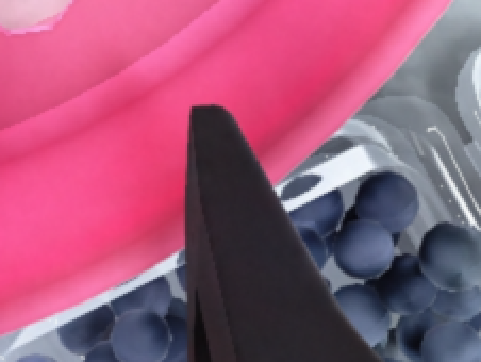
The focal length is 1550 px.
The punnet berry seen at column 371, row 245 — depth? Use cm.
31.5 cm
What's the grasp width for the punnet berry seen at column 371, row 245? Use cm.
1.2 cm
